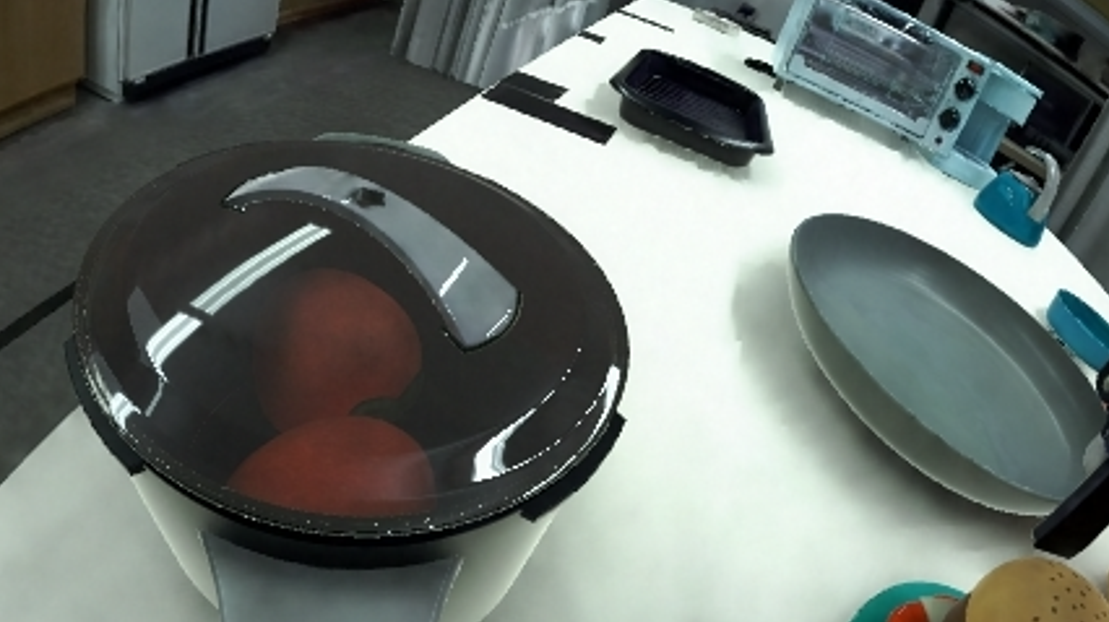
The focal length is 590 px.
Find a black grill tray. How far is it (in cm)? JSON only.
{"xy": [672, 94], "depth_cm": 62.2}
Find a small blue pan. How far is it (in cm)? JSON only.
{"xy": [1073, 329], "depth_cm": 42.9}
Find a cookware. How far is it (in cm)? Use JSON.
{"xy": [459, 318], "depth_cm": 9.4}
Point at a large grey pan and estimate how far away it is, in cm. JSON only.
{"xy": [987, 394], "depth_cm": 30.2}
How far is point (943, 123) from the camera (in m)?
0.82
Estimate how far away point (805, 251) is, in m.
0.35
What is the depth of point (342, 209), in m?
0.10
